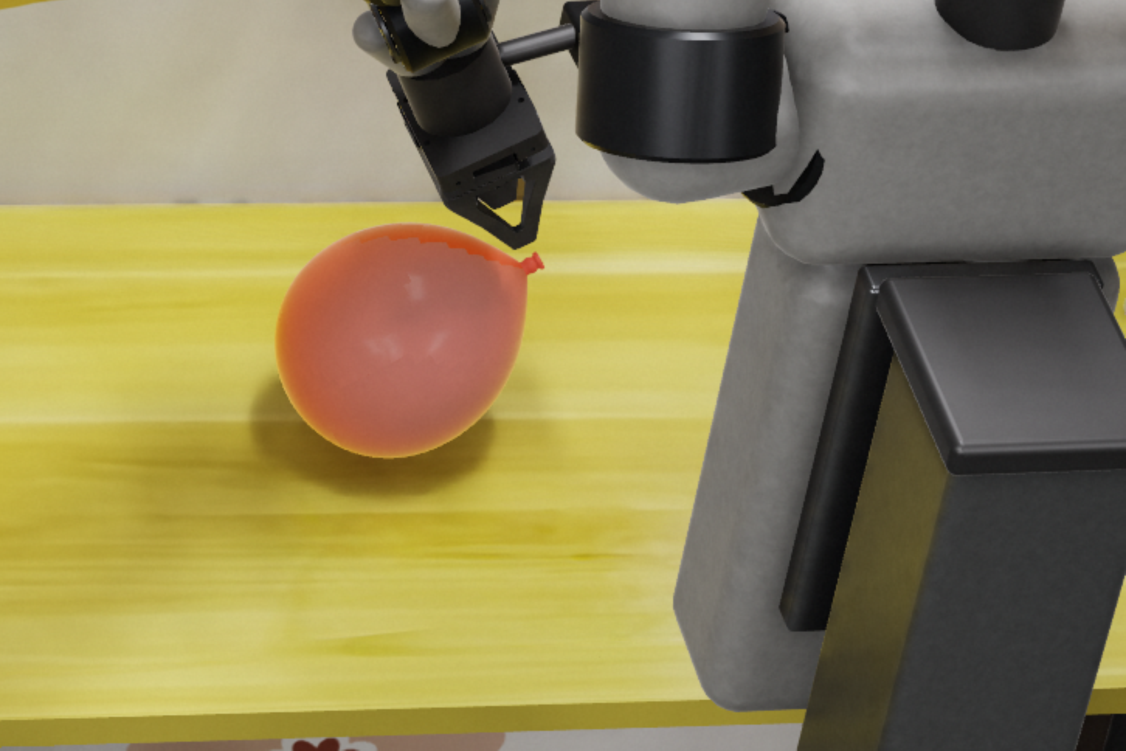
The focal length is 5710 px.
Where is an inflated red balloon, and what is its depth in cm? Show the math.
Position in the image: (382, 385)
Endpoints: (364, 455), (429, 223)
Apparent size = √((429 - 364)² + (455 - 223)²) = 241 px
Physical size ≈ 13.8 cm
Depth = focal length × physical size / apparent size = 5710 × 13.8 / 241 = 327.0 cm
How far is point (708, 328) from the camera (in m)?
3.435
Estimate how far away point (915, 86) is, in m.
2.664
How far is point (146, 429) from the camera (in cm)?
329.1
